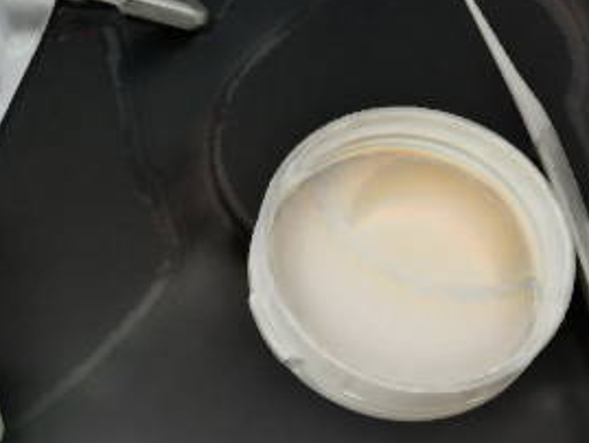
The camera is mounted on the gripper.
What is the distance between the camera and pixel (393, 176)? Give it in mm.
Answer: Approx. 185 mm
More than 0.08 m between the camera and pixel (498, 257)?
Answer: Yes
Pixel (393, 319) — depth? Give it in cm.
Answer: Approx. 17.1 cm
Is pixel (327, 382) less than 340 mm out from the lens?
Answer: Yes
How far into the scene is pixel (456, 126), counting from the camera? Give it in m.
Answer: Approx. 0.176 m
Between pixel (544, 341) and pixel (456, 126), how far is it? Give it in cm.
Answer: Approx. 4.4 cm
